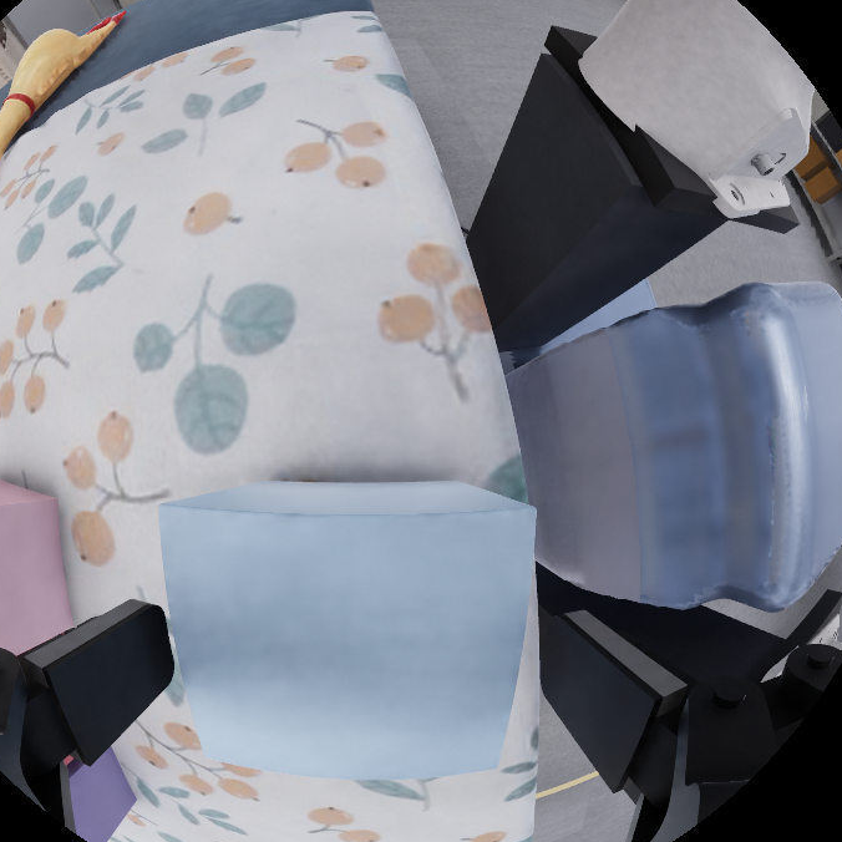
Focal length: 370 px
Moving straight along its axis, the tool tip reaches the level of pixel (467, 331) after 2 inches.
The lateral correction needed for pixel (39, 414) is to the left.
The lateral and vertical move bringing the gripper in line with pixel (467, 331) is 2 inches to the right and 4 inches up.
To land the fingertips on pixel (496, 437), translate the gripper 2 inches to the right, 2 inches up and 2 inches forward.
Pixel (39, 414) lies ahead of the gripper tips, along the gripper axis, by 2 inches.
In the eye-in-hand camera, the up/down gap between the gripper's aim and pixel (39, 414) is 2 inches up.
